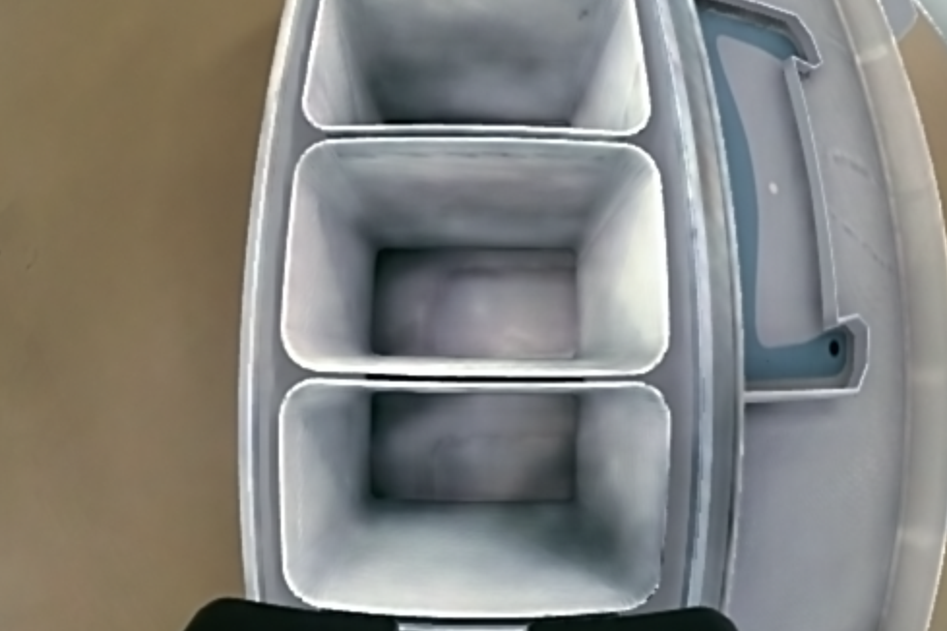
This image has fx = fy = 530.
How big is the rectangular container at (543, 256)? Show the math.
Physical span ≈ 9.3 cm
Edge pixels: (286, 257), (665, 257)
Apparent span = 665 − 286 = 379 px
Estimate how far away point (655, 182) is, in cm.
12.1
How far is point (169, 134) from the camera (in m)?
0.233
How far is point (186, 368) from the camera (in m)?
0.212
